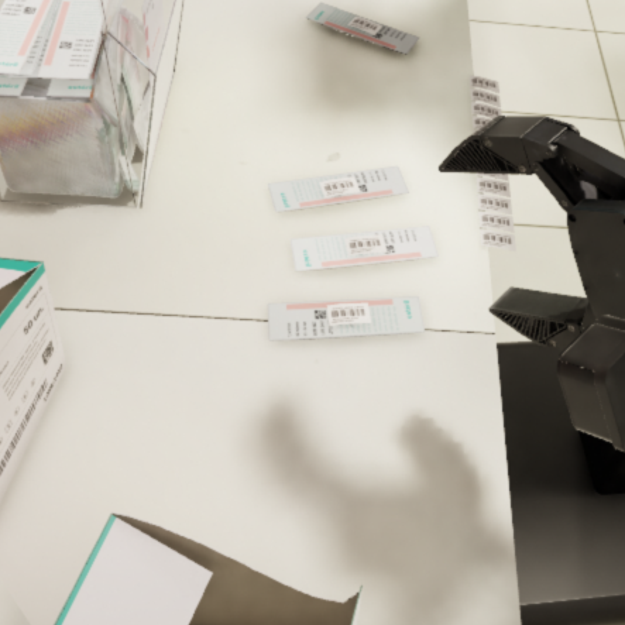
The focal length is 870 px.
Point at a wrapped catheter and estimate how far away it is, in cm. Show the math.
Location: (390, 319)
Opposite edges: (268, 322), (421, 315)
Apparent span = √((421 − 268)² + (322 − 315)²) = 153 px
Actual span ≈ 12.3 cm
Distance = focal length × actual span ÷ apparent span = 870 × 12.3 ÷ 153 = 69.9 cm
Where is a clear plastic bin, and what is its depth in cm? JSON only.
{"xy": [88, 123], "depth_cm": 68.9}
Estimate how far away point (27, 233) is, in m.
0.732
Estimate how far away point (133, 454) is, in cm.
61.3
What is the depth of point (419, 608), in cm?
56.7
